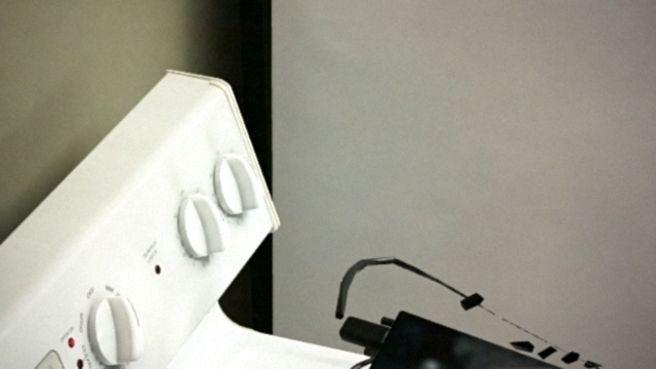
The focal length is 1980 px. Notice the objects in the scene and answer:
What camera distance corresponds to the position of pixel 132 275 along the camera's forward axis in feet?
4.834

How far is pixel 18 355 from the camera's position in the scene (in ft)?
4.373

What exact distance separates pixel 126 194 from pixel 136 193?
1.2cm

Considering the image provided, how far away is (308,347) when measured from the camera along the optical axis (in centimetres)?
173.1

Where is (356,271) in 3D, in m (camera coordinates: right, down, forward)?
(0.016, 0.048, 1.110)

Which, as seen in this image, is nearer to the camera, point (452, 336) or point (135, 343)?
point (452, 336)

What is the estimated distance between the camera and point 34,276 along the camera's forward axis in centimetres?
137.9

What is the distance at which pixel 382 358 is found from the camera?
1.041 m

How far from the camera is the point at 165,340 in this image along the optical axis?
59.20 inches

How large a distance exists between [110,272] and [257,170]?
25.6cm

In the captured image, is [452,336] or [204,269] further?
[204,269]

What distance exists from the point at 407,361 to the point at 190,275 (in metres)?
0.535

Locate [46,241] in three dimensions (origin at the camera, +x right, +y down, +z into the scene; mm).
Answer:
(-201, 41, 1420)

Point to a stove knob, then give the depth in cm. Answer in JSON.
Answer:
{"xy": [198, 214], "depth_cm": 154.9}

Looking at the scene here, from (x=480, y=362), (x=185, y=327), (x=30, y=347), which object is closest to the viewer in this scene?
(x=480, y=362)

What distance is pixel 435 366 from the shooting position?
3.378 feet

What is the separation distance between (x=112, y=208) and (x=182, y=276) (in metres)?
0.102

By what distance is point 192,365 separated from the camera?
1.693 meters
